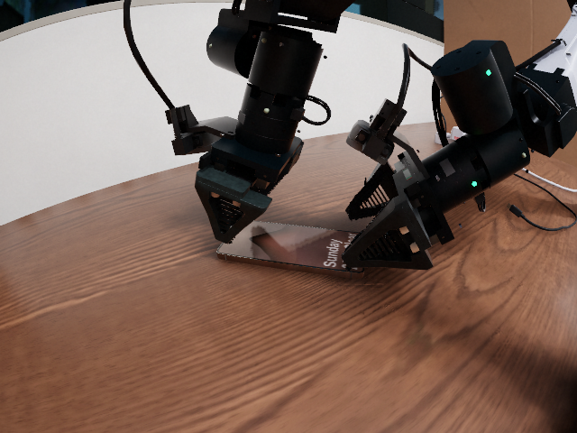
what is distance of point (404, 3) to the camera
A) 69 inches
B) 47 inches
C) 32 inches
C) 32 inches
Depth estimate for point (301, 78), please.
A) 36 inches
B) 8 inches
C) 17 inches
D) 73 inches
B) 8 inches
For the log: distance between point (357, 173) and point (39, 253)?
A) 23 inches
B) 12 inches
A) 23 inches
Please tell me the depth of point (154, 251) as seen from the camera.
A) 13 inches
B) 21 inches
A) 13 inches
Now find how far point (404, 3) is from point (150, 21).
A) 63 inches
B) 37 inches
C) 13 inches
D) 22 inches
B) 37 inches
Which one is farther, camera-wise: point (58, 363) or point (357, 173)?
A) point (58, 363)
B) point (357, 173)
B) point (357, 173)
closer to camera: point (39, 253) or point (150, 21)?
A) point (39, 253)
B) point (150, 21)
A) point (39, 253)
